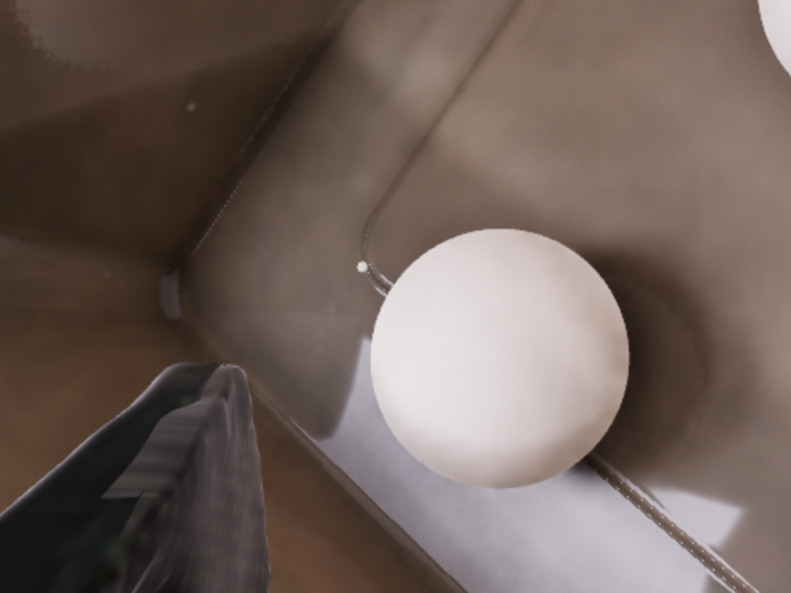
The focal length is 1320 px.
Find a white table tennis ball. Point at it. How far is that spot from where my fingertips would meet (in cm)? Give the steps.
Where the fingertips would meet: pixel (639, 462), depth: about 10.2 cm
White table tennis ball: pixel (449, 344), depth: about 18.8 cm
Ahead = object depth - fingertip depth = 18.8 - 10.2 = 8.6 cm
Right of the fingertips: about -2.2 cm
Down from the fingertips: about 0.2 cm
Straight-line distance = sqrt(ahead^2 + right^2 + down^2) = sqrt(8.6^2 + (-2.2)^2 + 0.2^2) = 8.9 cm
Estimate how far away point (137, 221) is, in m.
0.254
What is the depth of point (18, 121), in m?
0.229
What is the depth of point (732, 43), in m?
0.225
